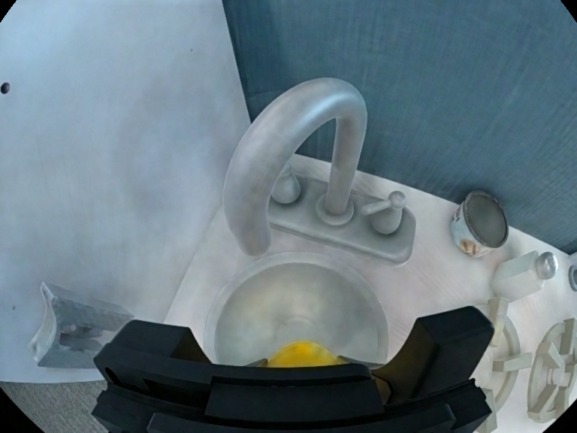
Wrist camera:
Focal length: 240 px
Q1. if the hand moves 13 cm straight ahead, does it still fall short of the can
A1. no

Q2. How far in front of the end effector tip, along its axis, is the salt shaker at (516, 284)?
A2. 1.8 cm

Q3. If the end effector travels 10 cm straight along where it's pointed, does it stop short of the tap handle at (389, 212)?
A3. no

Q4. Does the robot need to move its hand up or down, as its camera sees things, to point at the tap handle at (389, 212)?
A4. up

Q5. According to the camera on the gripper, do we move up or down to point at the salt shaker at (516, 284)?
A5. up

